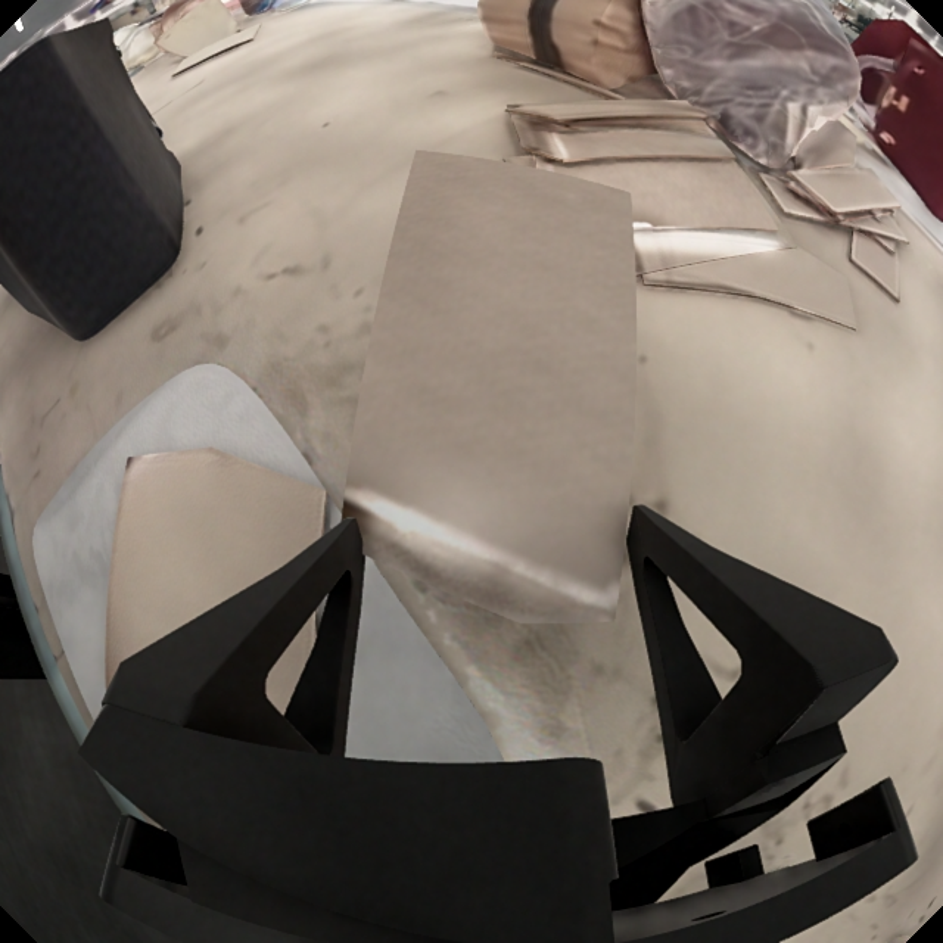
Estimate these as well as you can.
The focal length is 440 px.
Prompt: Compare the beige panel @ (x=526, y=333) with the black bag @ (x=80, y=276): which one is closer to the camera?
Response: The beige panel

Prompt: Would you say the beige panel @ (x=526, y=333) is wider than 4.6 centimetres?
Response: Yes

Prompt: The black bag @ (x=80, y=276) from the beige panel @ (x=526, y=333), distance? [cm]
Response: 33.1 centimetres

